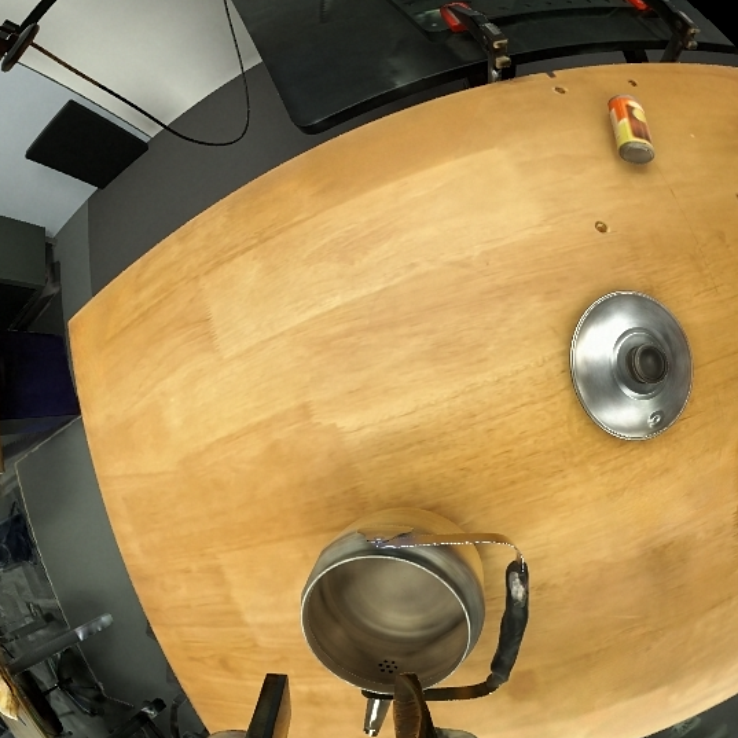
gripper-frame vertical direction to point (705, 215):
up
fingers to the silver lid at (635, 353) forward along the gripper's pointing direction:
3 in
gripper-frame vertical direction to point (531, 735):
down
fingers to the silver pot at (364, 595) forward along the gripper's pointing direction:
6 in
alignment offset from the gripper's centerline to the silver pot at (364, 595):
right by 1 in / down by 2 in
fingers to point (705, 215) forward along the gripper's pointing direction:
3 in
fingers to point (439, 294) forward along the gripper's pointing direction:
6 in
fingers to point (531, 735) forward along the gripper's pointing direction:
4 in
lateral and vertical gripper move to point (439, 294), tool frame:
right by 3 in / up by 6 in
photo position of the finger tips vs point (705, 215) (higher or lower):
lower
